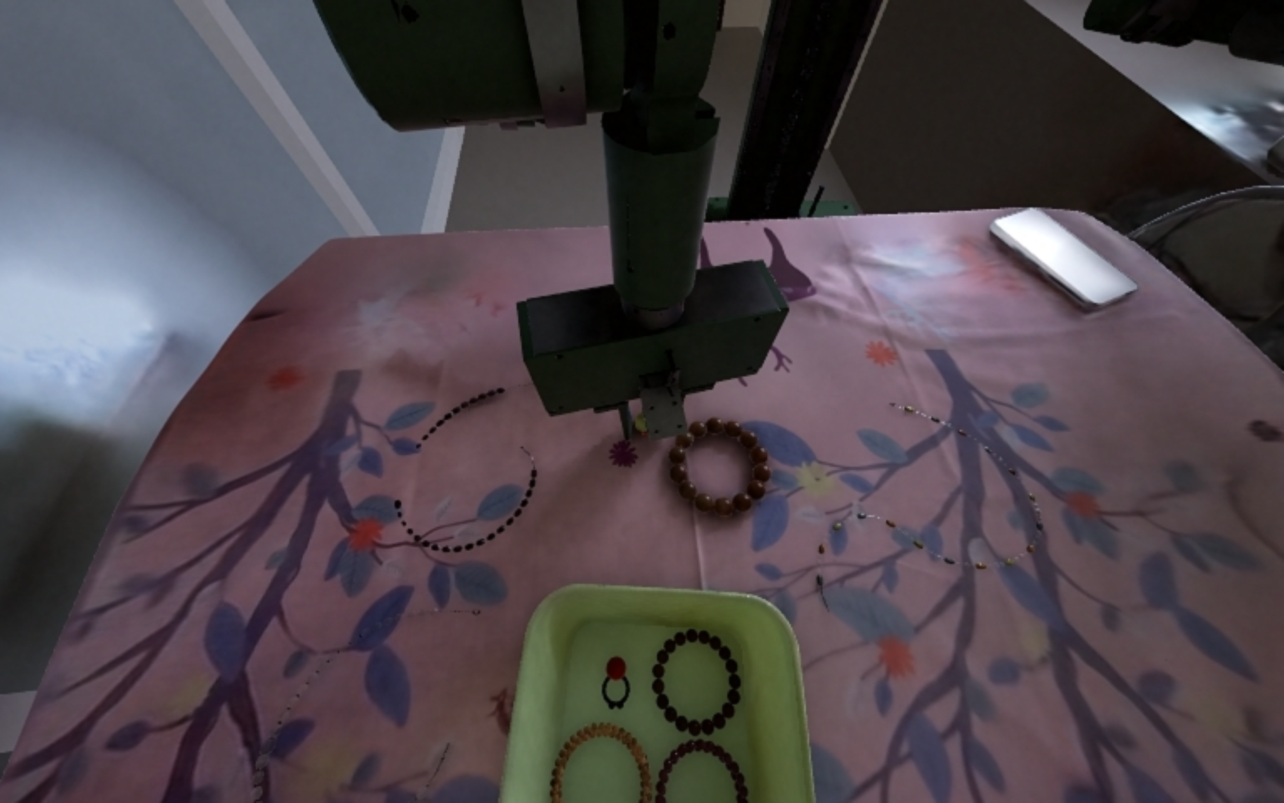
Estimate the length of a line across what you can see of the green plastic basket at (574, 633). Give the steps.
True size ≈ 17.7 cm
Edges: (515, 693), (804, 693)
Size in pixels = 804 - 515 = 289 px
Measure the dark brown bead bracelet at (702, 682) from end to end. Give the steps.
True size ≈ 6.2 cm
Edges: (652, 682), (740, 682)
Size in pixels = 740 - 652 = 88 px
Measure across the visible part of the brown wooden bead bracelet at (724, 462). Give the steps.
True size ≈ 8.9 cm
Edges: (683, 498), (755, 435)
Size in pixels = √((755 - 683)² + (498 - 435)²) = 96 px
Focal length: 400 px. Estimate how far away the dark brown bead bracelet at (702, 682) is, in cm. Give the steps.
Depth = focal length · true size / size in pixels = 400 · 6.2 / 88 = 28.2 cm
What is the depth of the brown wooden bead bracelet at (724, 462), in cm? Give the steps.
Depth = focal length · true size / size in pixels = 400 · 8.9 / 96 = 37.1 cm
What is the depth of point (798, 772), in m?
0.23
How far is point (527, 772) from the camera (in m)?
0.24
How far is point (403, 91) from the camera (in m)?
0.10
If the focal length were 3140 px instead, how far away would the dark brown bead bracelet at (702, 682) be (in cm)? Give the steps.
Depth = focal length · true size / size in pixels = 3140 · 6.2 / 88 = 221.2 cm
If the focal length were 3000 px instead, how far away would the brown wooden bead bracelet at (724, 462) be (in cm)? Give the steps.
Depth = focal length · true size / size in pixels = 3000 · 8.9 / 96 = 278.1 cm
